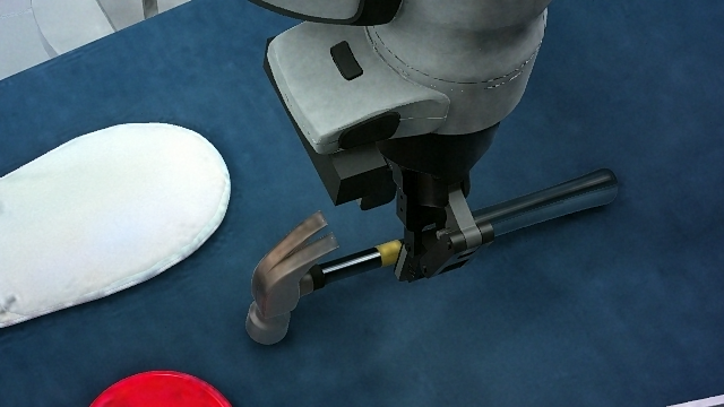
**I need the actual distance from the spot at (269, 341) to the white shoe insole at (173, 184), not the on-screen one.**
0.4 feet

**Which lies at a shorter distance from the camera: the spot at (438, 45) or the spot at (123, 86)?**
The spot at (438, 45)

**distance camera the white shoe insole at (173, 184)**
4.1 feet

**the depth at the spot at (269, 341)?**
4.0 feet

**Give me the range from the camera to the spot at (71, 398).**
3.9 feet

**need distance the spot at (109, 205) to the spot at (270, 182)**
0.3 feet

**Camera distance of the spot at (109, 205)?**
4.1 feet

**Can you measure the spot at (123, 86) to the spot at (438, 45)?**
1.2 feet

